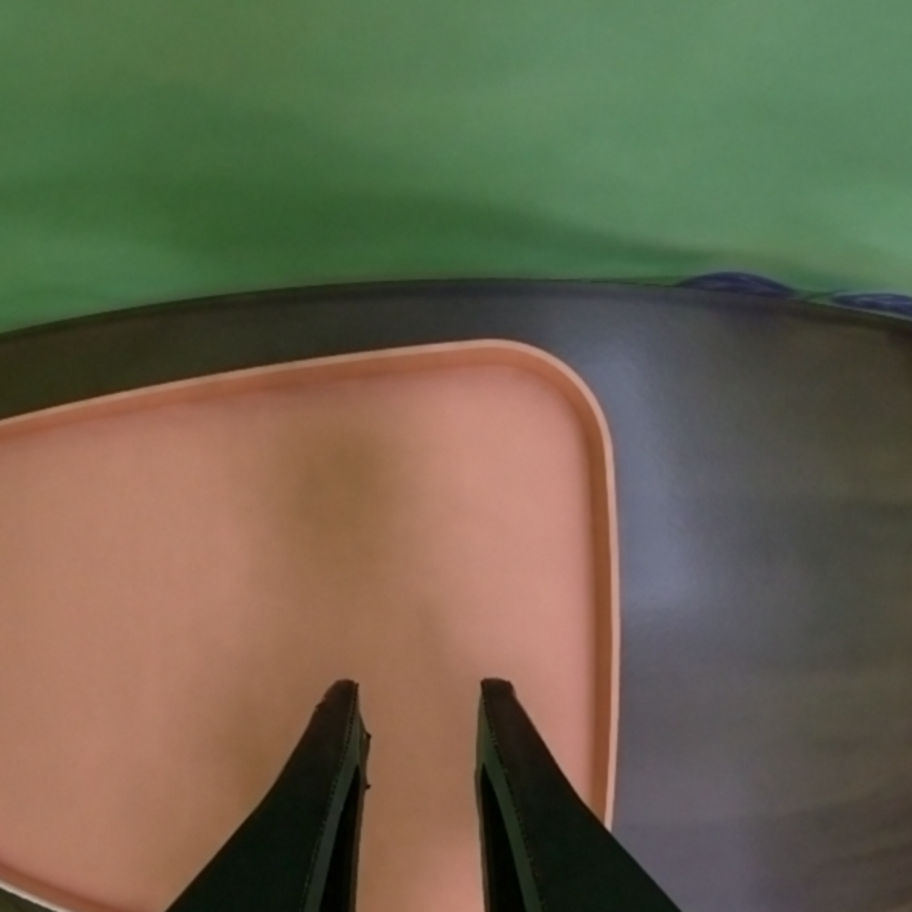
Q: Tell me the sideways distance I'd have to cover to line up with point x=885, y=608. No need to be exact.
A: Right 19 centimeters
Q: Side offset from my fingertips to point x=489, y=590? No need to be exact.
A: Right 2 centimeters
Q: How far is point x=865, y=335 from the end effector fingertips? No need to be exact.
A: 22 centimeters
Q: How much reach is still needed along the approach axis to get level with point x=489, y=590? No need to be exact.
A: 6 centimeters
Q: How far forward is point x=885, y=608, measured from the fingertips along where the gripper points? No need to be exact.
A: 6 centimeters
